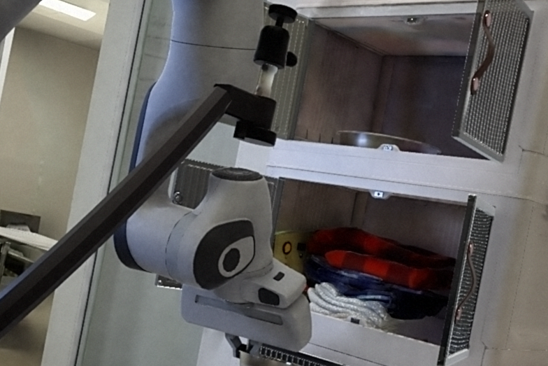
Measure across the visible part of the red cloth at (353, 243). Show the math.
Real span ≈ 21.7 cm
Opposite edges: (308, 238), (436, 253)
Span in pixels = √((436 − 308)² + (253 − 238)²) = 129 px
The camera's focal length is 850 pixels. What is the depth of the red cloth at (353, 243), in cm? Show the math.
Depth = focal length × real span / span in pixels = 850 × 21.7 / 129 = 143.0 cm
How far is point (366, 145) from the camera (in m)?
1.414
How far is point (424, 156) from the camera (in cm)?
122.6
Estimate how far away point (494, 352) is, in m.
1.130
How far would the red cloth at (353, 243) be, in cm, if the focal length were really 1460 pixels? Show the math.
Depth = focal length × real span / span in pixels = 1460 × 21.7 / 129 = 245.6 cm
